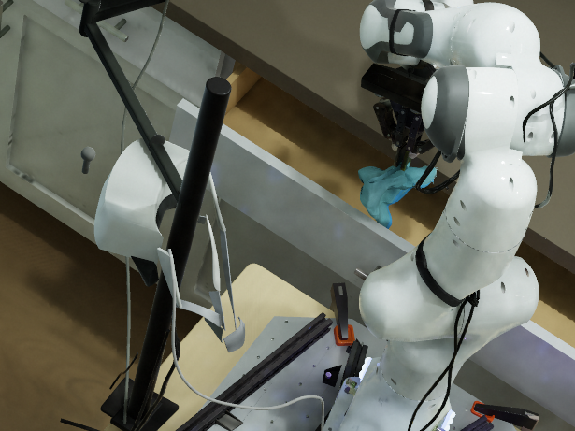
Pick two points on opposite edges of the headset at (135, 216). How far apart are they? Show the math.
Physical size ≈ 9.0 cm
Edges: (95, 215), (162, 218)
Apparent size = √((162 − 95)² + (218 − 215)²) = 67 px
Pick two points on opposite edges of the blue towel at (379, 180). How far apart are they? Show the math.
Physical size ≈ 8.0 cm
Edges: (361, 169), (403, 195)
Apparent size = √((403 − 361)² + (195 − 169)²) = 49 px
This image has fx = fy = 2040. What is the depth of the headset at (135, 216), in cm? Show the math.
Depth = focal length × physical size ÷ apparent size = 2040 × 9.0 ÷ 67 = 274.0 cm
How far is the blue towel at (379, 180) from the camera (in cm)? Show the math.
Depth = focal length × physical size ÷ apparent size = 2040 × 8.0 ÷ 49 = 333.1 cm
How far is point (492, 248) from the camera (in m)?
2.62
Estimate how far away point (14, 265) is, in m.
4.10
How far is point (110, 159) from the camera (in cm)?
382.3
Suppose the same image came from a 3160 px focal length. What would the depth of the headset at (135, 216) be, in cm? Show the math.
Depth = focal length × physical size ÷ apparent size = 3160 × 9.0 ÷ 67 = 424.5 cm
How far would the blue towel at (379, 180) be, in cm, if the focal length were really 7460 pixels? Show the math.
Depth = focal length × physical size ÷ apparent size = 7460 × 8.0 ÷ 49 = 1218.0 cm
